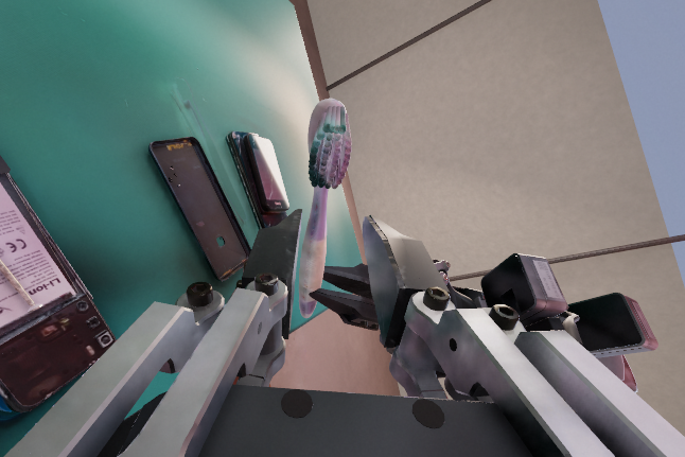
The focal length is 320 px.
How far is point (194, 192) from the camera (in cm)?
38.7
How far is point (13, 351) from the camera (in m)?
0.202
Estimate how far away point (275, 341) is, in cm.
7.6
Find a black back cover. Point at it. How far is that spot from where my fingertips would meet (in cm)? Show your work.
Where the fingertips would meet: pixel (333, 217), depth: about 13.5 cm
Black back cover: pixel (194, 203), depth: about 38.3 cm
Ahead = object depth - fingertip depth = 38.3 - 13.5 = 24.8 cm
Right of the fingertips: about -14.5 cm
Down from the fingertips: about -4.9 cm
Distance = sqrt(ahead^2 + right^2 + down^2) = sqrt(24.8^2 + (-14.5)^2 + (-4.9)^2) = 29.1 cm
